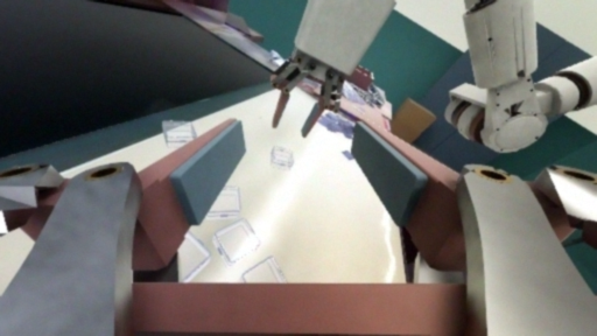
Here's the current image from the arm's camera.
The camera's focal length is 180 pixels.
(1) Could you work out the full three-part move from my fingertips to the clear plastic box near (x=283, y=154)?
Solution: Left 0.026 m, down 0.099 m, forward 0.181 m
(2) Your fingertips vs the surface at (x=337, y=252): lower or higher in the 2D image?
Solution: Higher
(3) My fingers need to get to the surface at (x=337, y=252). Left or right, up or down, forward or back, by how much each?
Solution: Right 0.056 m, down 0.193 m, forward 0.053 m
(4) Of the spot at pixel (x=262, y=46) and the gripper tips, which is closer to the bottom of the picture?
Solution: The gripper tips
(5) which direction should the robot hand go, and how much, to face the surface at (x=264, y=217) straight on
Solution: Left 0.047 m, down 0.141 m
